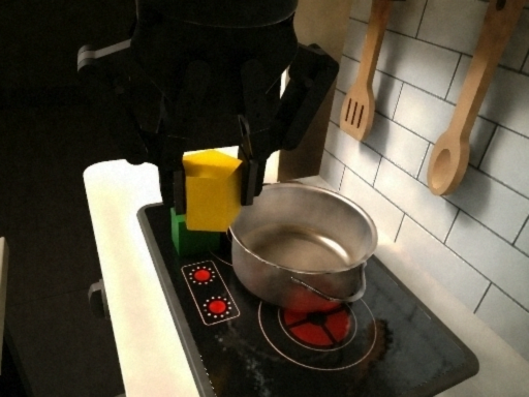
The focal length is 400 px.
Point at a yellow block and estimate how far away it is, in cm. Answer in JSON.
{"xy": [210, 184], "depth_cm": 23.7}
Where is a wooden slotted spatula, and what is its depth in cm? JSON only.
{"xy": [362, 113], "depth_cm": 38.6}
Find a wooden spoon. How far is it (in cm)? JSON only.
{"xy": [498, 21], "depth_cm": 25.1}
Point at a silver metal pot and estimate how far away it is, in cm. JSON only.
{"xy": [317, 250], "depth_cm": 37.6}
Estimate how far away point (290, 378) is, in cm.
26.3
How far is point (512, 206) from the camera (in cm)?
28.7
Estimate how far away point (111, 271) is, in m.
0.34
